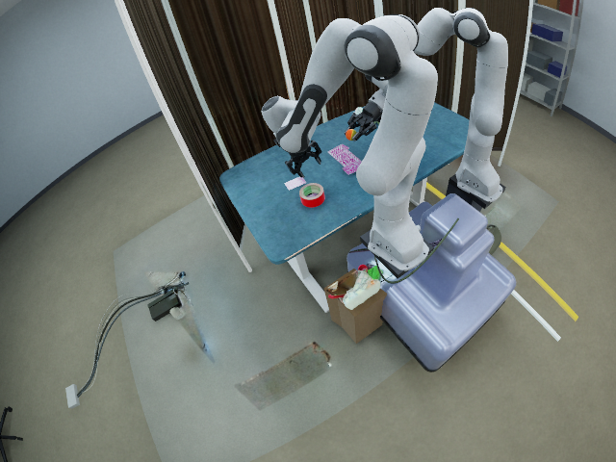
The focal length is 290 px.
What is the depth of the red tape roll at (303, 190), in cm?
113.7
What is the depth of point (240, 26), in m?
1.205
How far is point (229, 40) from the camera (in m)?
1.258
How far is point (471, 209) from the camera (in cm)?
100.3
